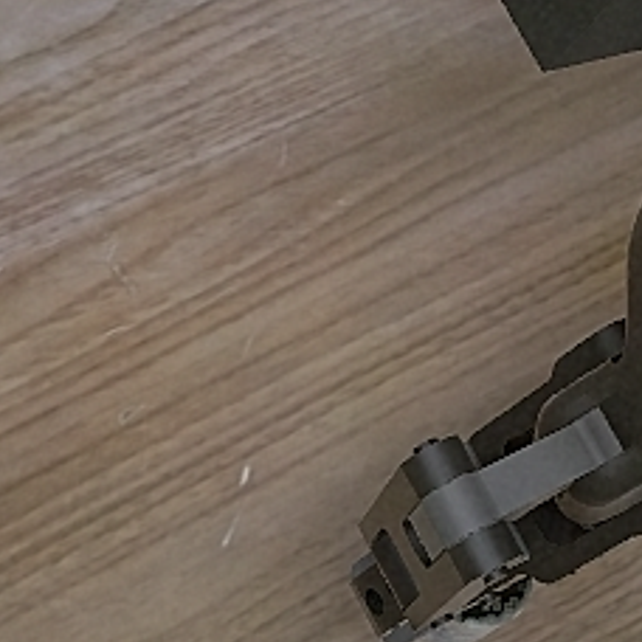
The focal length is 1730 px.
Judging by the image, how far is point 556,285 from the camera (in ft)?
1.666

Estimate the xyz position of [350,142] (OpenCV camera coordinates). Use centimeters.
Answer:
(0.9, -5.2, 51.3)

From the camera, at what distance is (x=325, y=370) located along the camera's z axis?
48.9cm

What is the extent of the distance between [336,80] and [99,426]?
0.415ft

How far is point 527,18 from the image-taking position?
27.9 centimetres

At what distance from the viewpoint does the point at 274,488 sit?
47.6 centimetres

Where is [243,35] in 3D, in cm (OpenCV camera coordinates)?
(-2.2, -8.4, 51.9)

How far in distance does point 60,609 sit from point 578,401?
0.670 ft

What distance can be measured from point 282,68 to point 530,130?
0.076 metres

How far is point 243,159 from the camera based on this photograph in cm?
50.6

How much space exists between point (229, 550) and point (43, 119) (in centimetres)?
13.4

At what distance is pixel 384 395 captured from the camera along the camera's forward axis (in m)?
0.489

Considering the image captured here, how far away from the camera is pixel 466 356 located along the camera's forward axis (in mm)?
497

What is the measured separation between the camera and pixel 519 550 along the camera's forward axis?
295mm

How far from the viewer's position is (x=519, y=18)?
0.281 metres

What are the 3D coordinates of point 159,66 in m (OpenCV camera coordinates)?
(-0.046, -0.073, 0.512)
